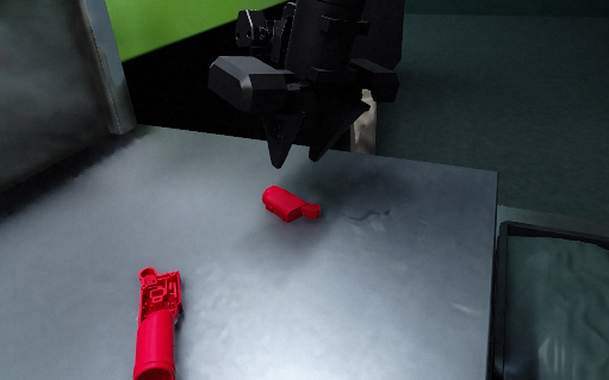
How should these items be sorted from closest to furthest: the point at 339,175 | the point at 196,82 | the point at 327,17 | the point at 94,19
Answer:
the point at 327,17
the point at 339,175
the point at 94,19
the point at 196,82

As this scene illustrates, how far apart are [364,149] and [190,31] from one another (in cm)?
108.2

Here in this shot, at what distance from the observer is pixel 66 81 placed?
0.599 m

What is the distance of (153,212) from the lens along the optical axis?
484mm

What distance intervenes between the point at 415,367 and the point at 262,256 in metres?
0.169

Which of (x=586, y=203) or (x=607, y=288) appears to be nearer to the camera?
(x=607, y=288)

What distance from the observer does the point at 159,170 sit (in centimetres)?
56.9

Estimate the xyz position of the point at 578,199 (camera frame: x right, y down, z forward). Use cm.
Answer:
(116.7, 4.1, 187.5)

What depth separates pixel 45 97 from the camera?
1.886ft

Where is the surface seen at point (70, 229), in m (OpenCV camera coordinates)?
(-0.247, 0.042, 0.464)

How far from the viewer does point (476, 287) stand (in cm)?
36.2

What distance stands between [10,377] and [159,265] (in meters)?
0.137

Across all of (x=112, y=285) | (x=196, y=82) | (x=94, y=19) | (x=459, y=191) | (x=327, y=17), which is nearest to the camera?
(x=327, y=17)

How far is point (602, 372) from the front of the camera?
2.181ft

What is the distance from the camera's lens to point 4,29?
513 mm

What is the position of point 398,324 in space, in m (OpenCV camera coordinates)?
(0.071, 0.102, 0.333)

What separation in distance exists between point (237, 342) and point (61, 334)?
140mm

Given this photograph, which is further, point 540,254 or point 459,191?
point 540,254

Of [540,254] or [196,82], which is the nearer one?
[540,254]

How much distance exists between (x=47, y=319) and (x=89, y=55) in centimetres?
40.9

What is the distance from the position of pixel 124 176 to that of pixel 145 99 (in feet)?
1.486

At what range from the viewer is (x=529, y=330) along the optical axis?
0.746 meters

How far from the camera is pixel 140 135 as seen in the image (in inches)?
26.58
